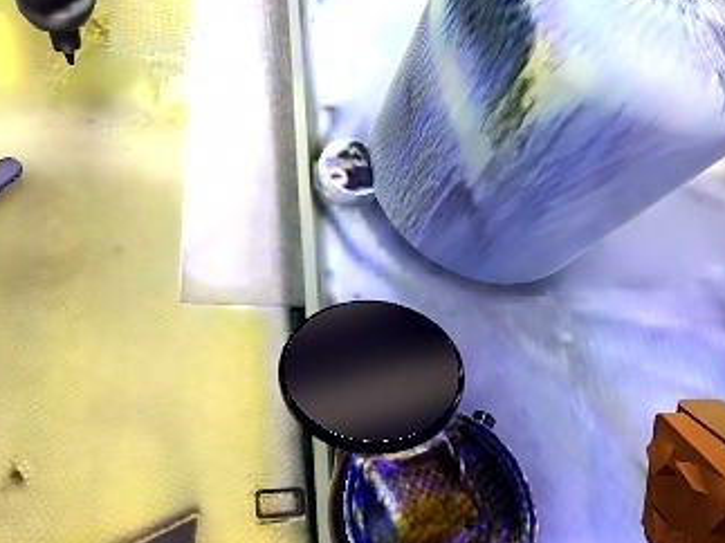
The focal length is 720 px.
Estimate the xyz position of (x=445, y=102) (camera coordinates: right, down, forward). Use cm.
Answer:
(1.8, -3.7, 15.8)

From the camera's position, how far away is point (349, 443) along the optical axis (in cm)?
15.7

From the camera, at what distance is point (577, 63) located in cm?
12.9

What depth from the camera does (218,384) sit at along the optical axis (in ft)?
0.806

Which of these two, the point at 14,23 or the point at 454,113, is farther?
the point at 14,23

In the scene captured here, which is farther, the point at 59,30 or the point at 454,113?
the point at 59,30

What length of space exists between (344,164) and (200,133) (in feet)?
0.352

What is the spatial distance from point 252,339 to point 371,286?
0.077 metres

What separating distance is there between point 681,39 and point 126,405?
18.9cm

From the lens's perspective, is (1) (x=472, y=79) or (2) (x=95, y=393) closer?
(1) (x=472, y=79)

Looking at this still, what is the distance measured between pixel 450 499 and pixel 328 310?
0.177ft

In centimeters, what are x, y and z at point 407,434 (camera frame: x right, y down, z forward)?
(1.0, 3.6, 15.9)

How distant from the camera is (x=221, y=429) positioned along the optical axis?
0.786 feet

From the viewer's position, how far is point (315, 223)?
0.198 meters

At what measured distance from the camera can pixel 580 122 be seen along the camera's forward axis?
138 mm

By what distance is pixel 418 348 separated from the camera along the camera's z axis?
176 mm

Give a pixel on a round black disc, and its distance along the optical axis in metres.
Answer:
(326, 378), 0.169 metres

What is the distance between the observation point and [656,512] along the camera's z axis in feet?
0.203
